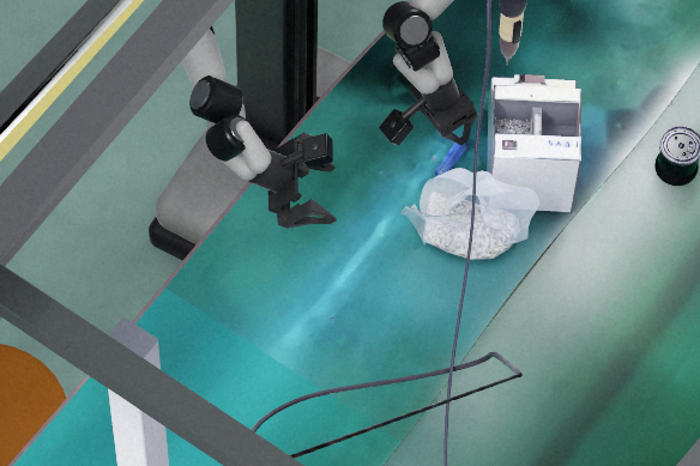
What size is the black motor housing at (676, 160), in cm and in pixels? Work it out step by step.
Physical size: about 9.8 cm
Opposite edges: (670, 184), (686, 127)
Size in pixels = sqrt((686 - 670)^2 + (184 - 127)^2) = 59 px
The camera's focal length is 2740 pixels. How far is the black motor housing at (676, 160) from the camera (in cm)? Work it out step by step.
Depth = focal length * physical size / size in pixels = 2740 * 9.8 / 59 = 455.1 cm
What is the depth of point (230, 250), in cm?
435.7
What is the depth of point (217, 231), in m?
4.374
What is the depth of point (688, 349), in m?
4.316
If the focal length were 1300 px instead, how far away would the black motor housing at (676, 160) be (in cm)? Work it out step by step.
Depth = focal length * physical size / size in pixels = 1300 * 9.8 / 59 = 215.9 cm
